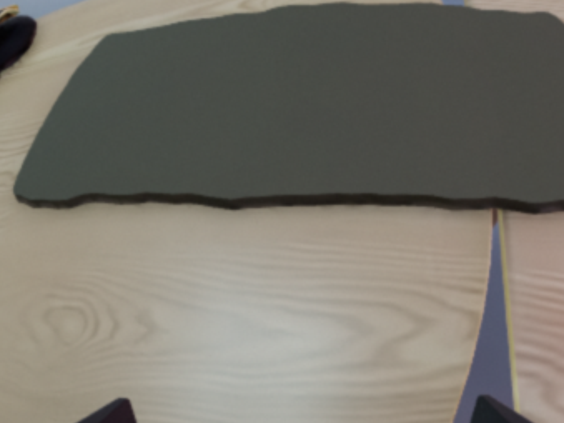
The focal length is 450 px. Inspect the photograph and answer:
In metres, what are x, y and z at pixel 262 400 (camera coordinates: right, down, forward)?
(-0.013, 0.109, 0.247)

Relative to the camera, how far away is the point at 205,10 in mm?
490

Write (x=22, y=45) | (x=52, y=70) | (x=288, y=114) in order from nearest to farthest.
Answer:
(x=288, y=114) < (x=52, y=70) < (x=22, y=45)

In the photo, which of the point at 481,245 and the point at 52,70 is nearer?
the point at 481,245

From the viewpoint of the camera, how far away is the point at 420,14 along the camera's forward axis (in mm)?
395

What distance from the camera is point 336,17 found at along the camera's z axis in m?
0.41

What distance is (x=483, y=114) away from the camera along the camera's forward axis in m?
0.31

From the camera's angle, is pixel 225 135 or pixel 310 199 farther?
pixel 225 135

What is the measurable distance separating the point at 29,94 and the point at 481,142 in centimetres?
50.2

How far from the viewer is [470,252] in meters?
0.27

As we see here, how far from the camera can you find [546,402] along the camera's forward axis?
20.8cm

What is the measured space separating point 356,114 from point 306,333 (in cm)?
16.9

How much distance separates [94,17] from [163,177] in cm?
37.1

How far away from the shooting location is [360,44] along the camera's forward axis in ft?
1.25

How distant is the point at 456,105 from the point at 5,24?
0.66 meters

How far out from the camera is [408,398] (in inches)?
9.05

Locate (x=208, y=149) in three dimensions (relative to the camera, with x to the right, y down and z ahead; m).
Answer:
(-0.057, -0.049, 0.347)

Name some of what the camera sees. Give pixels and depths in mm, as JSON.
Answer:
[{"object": "dark olive slab", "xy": [243, 122], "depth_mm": 354}]
